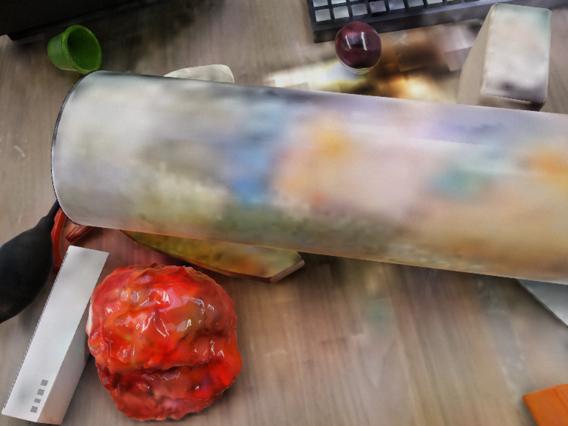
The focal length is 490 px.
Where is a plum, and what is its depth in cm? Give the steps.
Position in the image: (359, 58)
Endpoints: (344, 26), (372, 67)
Span in the image = sqrt((372 - 344)**2 + (67 - 26)**2) = 50 px
Physical span ~ 4.9 cm
Distance = focal length * physical span / span in the image = 490 * 4.9 / 50 = 48.0 cm
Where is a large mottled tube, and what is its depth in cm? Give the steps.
Position in the image: (337, 185)
Endpoints: (306, 252), (321, 91)
Span in the image = sqrt((321 - 306)**2 + (252 - 91)**2) = 162 px
Physical span ~ 11.3 cm
Distance = focal length * physical span / span in the image = 490 * 11.3 / 162 = 34.2 cm
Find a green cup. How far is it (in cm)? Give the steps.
Position in the image: (80, 51)
Endpoints: (56, 66), (96, 39)
Span in the image = sqrt((96 - 56)**2 + (66 - 39)**2) = 48 px
Physical span ~ 5.5 cm
Distance = focal length * physical span / span in the image = 490 * 5.5 / 48 = 56.1 cm
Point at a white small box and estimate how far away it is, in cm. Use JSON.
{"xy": [53, 381], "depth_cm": 38.8}
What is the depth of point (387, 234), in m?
0.325
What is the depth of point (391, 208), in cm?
31.6
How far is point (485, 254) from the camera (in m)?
0.325
